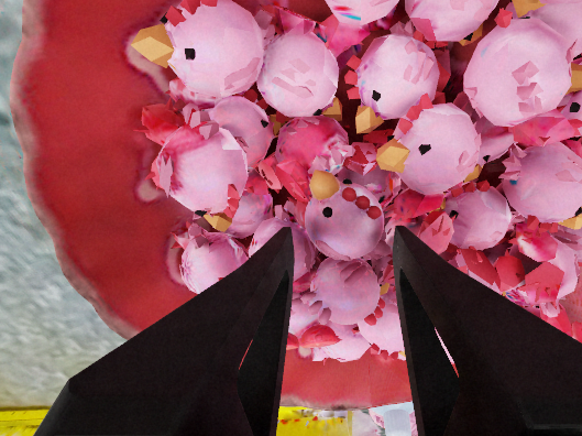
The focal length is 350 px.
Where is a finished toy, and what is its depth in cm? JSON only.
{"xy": [338, 225], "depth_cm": 11.2}
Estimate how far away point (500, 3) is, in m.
0.120
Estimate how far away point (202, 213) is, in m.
0.112
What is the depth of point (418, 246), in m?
0.095
